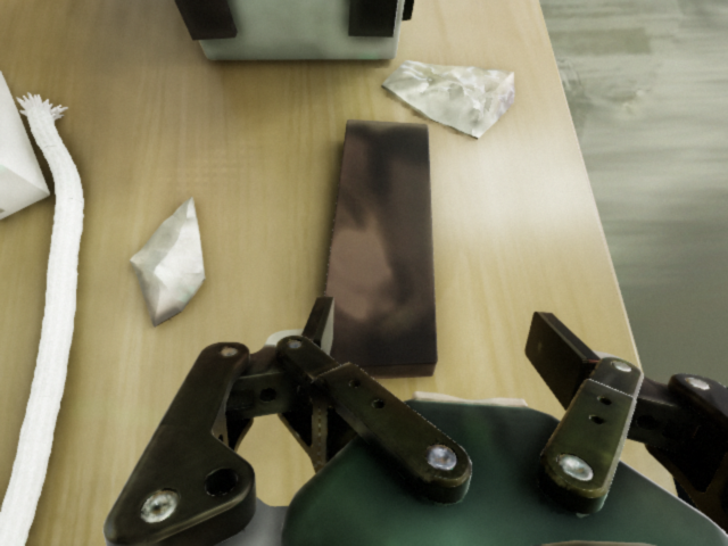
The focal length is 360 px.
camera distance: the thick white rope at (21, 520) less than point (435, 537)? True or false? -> false
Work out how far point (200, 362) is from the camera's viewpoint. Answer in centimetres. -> 10.0
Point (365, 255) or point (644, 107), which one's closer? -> point (365, 255)
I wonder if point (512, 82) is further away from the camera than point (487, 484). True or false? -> true
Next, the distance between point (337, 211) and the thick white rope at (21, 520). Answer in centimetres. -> 21.2
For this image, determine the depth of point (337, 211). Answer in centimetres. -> 21.3
